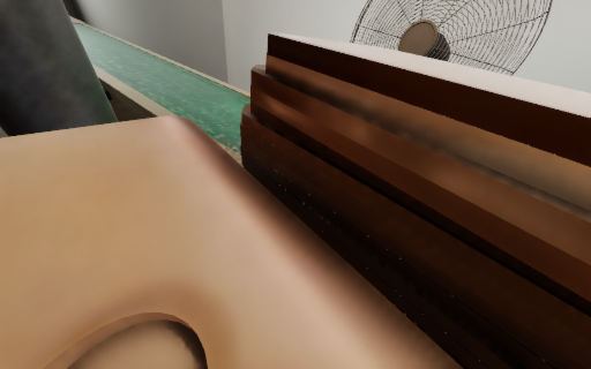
### The brown panel located at (485, 100) is how far from the camera? Measure in m. Leave out the unit.
0.029

### The spot at pixel (142, 349) is how far from the camera? Measure in m. Leave out the unit.
0.034

### The spot at pixel (35, 92) is how far from the camera? Measure in m. Leave out the unit.
0.295

### The spot at pixel (309, 58) is how far from the camera? Measure in m. Leave out the unit.
0.047

### The spot at pixel (300, 287) is how far from the camera? Measure in m. Leave out the unit.
0.042

### The spot at pixel (147, 149) is how far from the camera? Measure in m. Leave out the unit.
0.072

### closest to cam between the spot at pixel (409, 228) and the spot at pixel (25, 43)?
spot at pixel (409, 228)

### Determine the distance from the brown panel located at (485, 100) to the spot at pixel (25, 43). Measure in m. Leave out the unit.
0.510

